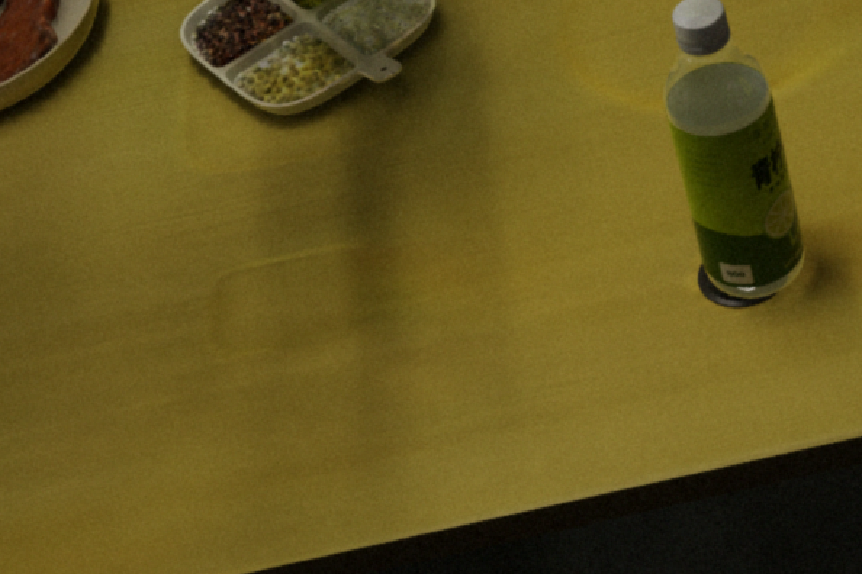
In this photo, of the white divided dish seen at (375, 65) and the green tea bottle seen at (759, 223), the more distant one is the white divided dish.
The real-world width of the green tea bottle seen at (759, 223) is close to 0.06m.
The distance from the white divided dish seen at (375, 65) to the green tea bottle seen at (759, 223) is 0.38m.
